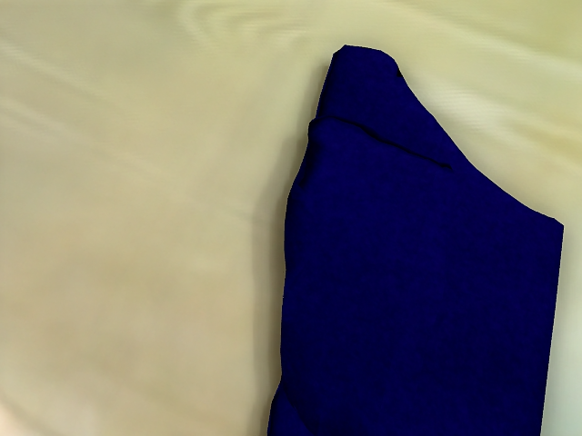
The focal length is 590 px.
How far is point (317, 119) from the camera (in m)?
0.208
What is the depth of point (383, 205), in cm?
19.4
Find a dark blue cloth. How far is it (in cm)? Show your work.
Pixel: (368, 252)
Edges: (284, 238), (560, 261)
Span in the image = sqrt((560 - 284)^2 + (261 - 238)^2) = 277 px
True span ≈ 8.9 cm
Distance from the camera = focal length * true span / span in the image = 590 * 8.9 / 277 = 19.0 cm
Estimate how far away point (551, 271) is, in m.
0.189
